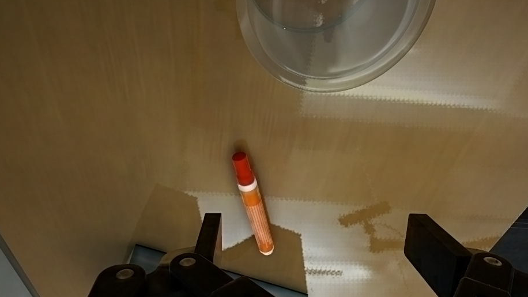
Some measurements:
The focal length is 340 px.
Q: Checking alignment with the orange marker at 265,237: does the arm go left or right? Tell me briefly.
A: The orange marker at 265,237? left.
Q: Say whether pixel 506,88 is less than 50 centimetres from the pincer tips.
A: yes
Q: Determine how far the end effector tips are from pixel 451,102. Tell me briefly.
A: Around 16.6 centimetres to pixel 451,102.
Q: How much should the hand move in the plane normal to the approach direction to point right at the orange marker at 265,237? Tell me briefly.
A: It's 1.4 centimetres to the left and 9.3 centimetres down.
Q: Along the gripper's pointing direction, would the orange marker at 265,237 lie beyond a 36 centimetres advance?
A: no
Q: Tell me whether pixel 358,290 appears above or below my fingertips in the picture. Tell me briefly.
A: In the picture, pixel 358,290 is below the fingertips.
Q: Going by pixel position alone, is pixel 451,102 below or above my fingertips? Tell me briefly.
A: In the photo, pixel 451,102 is above the fingertips.
